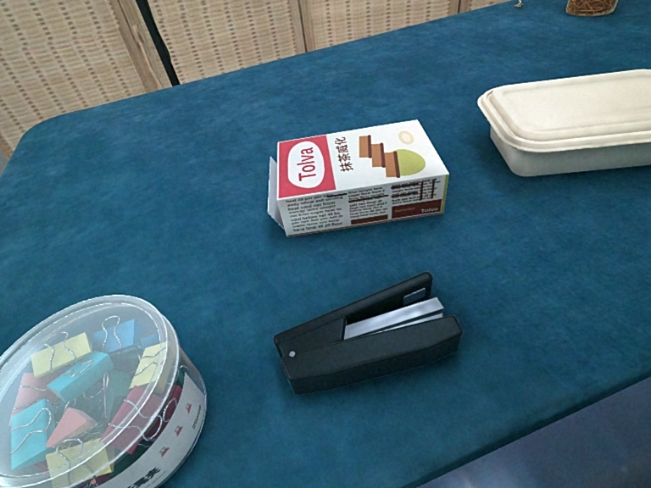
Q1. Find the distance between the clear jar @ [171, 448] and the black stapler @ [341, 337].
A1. About 11.4 centimeters

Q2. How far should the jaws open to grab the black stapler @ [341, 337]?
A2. About 5.2 centimeters

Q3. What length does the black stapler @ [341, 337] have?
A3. About 11.2 centimeters

